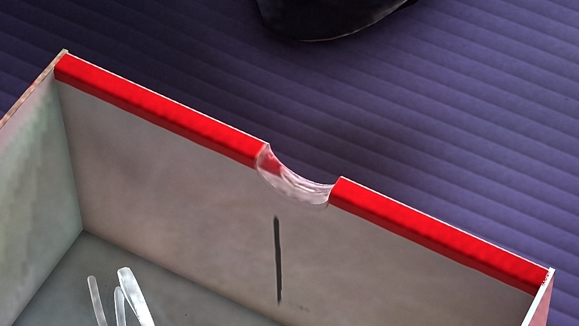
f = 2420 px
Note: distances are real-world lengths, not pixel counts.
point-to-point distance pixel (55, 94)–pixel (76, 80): 16 mm.
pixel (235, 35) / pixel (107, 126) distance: 148 mm.
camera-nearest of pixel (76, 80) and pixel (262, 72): Pixel (76, 80).
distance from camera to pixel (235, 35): 1037 mm.
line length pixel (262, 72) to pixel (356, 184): 176 mm.
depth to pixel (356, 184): 858 mm.
